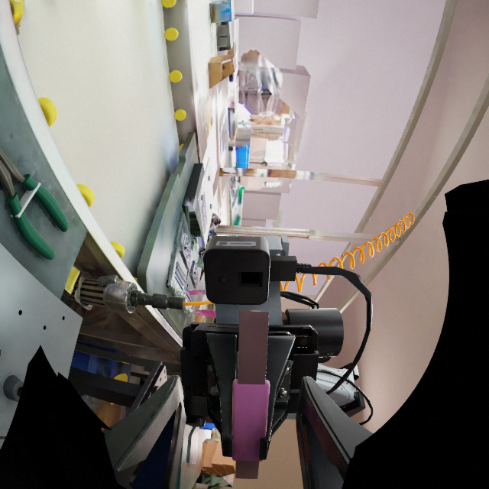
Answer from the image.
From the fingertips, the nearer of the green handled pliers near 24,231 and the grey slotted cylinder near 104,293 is the green handled pliers.
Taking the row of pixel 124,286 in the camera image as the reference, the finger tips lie below it.
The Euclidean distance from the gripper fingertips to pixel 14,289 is 190 mm.
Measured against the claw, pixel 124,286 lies left.
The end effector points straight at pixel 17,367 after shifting 187 mm to the left and 48 mm down.
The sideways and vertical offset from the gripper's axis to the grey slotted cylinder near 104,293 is 209 mm to the left and 85 mm down.
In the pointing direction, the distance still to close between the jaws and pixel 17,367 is 20 mm.
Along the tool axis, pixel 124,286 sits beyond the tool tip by 234 mm.
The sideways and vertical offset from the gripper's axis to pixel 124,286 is 177 mm to the left and 76 mm down.
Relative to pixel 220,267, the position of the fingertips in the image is lower.
